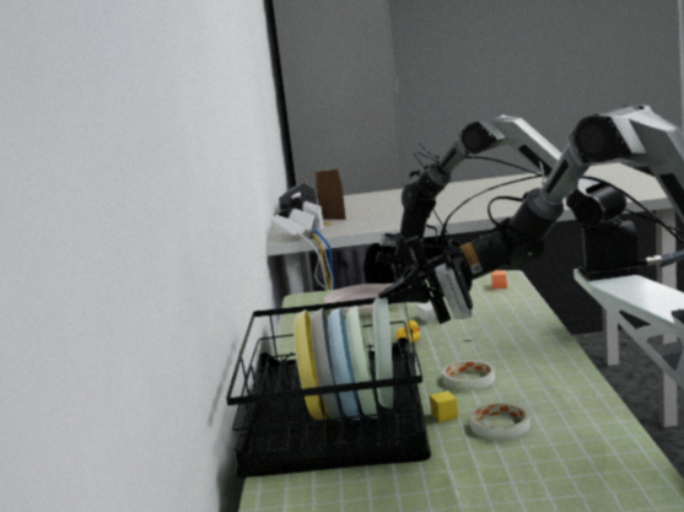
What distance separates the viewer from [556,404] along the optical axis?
137.0 centimetres

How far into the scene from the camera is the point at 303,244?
91.84 inches

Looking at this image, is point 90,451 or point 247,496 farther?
point 247,496

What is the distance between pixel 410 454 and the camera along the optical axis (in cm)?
123.7

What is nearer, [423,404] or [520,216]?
[520,216]

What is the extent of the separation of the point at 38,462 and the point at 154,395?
34.7 centimetres

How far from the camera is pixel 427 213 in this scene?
1929mm

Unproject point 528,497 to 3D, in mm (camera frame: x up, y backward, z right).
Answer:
(-321, -1115, 247)

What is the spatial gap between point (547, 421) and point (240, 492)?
541 mm

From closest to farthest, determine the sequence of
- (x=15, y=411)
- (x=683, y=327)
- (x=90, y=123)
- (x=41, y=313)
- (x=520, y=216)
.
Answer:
(x=15, y=411) → (x=41, y=313) → (x=90, y=123) → (x=520, y=216) → (x=683, y=327)

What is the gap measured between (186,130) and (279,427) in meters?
0.51

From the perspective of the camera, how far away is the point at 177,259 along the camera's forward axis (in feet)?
3.79

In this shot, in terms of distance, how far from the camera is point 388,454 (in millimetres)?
1240

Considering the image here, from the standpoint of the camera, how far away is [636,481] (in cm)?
112.5

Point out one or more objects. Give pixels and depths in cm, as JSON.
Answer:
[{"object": "tape roll", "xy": [512, 432], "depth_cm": 127.5}, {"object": "black dish rack", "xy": [265, 312], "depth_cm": 161.0}, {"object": "pale green plate", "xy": [384, 338], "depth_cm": 126.8}, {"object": "brown box", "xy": [333, 210], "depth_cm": 254.1}]

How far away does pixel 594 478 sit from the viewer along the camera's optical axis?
114.5 cm

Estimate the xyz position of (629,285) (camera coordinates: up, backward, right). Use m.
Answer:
(-0.055, -1.583, 0.537)

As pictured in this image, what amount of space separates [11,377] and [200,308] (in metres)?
0.71
